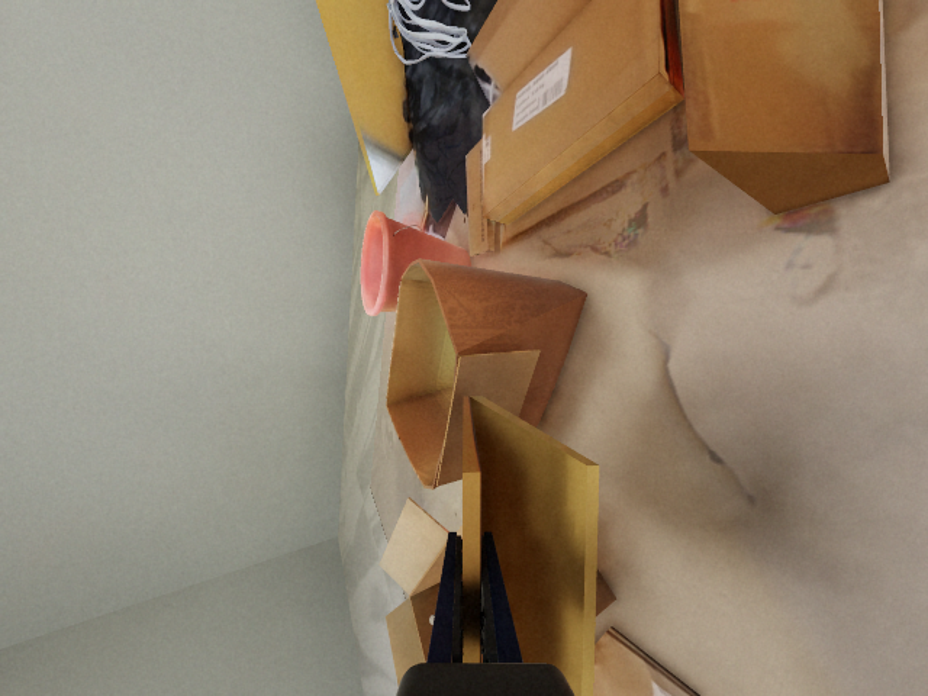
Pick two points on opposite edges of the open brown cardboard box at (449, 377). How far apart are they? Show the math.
Physical span ≈ 34.6 cm
Opposite edges: (389, 368), (550, 393)
Span in pixels = √((550 − 389)² + (393 − 368)²) = 163 px
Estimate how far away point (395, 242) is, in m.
0.68
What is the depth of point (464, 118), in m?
0.73
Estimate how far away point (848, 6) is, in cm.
22.3
